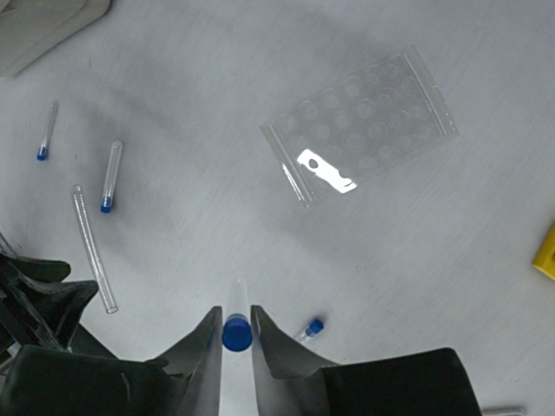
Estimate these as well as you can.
Projected onto the approach axis, the distance from the fingertips to the clear well plate seen at (285, 149) comes to 11.3cm.
Counting only the direction the gripper points, the clear tube seen at (84, 215) is ahead of the jaw tips by 18.3cm.
To center on the clear well plate seen at (285, 149), the arm must translate right.
Compared with the fingertips, the clear tube seen at (84, 215) sits off to the side by 19.2cm to the left.
